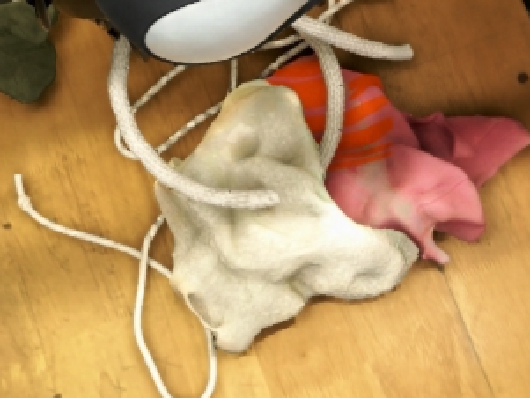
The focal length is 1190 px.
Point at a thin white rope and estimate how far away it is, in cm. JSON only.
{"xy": [39, 219], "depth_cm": 93.0}
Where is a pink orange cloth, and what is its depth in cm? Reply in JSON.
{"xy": [397, 148], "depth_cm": 87.5}
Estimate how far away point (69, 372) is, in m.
0.899
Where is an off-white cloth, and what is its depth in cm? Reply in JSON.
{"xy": [266, 134], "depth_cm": 87.5}
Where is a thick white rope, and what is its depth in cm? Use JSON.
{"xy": [124, 46], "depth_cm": 86.1}
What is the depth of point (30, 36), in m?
0.962
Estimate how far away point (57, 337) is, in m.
0.908
